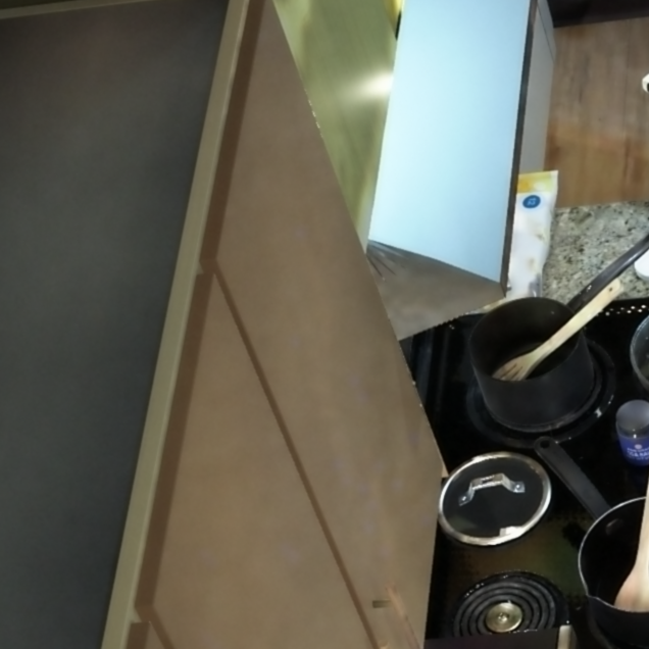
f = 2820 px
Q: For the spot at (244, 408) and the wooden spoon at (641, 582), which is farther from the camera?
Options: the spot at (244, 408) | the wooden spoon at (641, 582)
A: the wooden spoon at (641, 582)
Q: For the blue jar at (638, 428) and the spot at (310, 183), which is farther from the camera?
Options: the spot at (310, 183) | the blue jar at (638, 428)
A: the blue jar at (638, 428)
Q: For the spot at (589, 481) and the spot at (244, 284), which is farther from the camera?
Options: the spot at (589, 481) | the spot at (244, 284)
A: the spot at (589, 481)
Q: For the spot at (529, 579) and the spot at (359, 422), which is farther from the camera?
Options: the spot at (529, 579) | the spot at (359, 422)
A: the spot at (529, 579)
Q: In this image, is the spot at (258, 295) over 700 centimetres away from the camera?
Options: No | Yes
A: No
